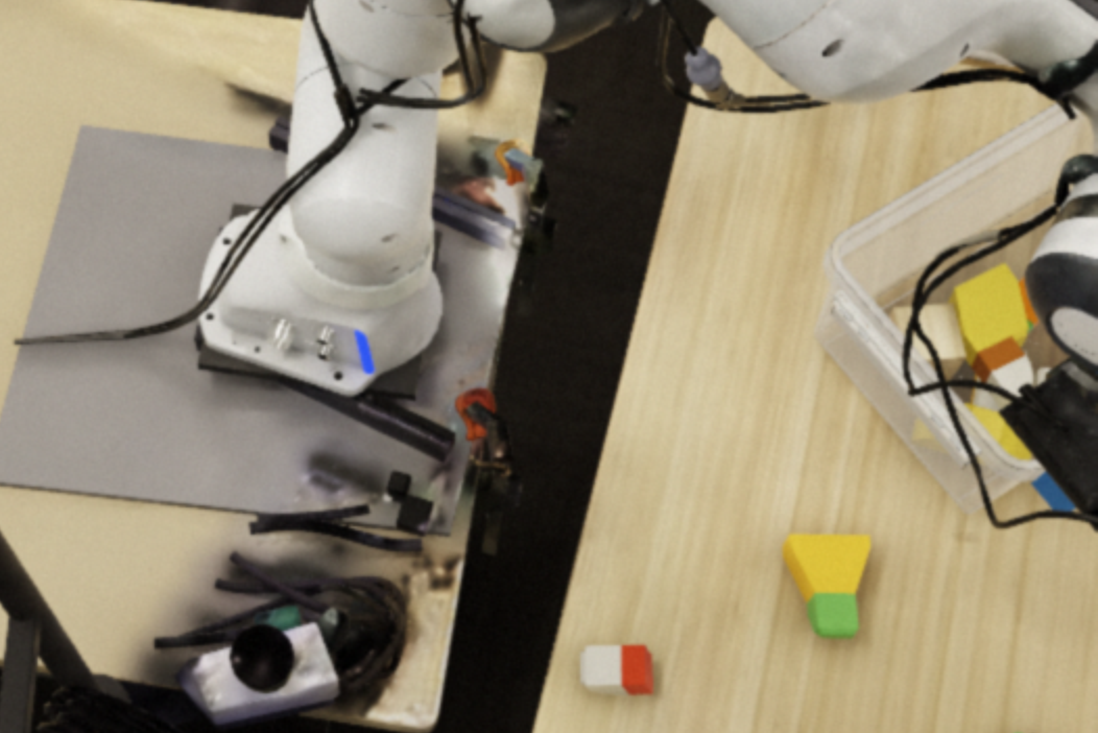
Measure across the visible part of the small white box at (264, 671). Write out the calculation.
Real span ≈ 12.8 cm
Opposite edges: (184, 690), (329, 657)
Span in pixels = √((329 - 184)² + (690 - 657)²) = 149 px
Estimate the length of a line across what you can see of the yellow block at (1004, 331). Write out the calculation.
Real span ≈ 5.3 cm
Opposite edges: (964, 344), (1026, 324)
Span in pixels = √((1026 - 964)² + (344 - 324)²) = 65 px
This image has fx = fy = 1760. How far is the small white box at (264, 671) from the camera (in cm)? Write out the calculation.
Depth = focal length · real span / span in pixels = 1760 · 12.8 / 149 = 151.2 cm
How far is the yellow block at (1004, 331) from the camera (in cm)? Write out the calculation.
Depth = focal length · real span / span in pixels = 1760 · 5.3 / 65 = 143.5 cm
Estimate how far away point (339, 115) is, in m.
1.265
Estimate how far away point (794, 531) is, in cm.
146.6
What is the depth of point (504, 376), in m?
2.512
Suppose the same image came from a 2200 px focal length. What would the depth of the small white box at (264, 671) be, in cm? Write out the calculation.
Depth = focal length · real span / span in pixels = 2200 · 12.8 / 149 = 189.0 cm
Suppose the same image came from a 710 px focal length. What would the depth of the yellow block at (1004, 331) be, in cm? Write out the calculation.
Depth = focal length · real span / span in pixels = 710 · 5.3 / 65 = 57.9 cm
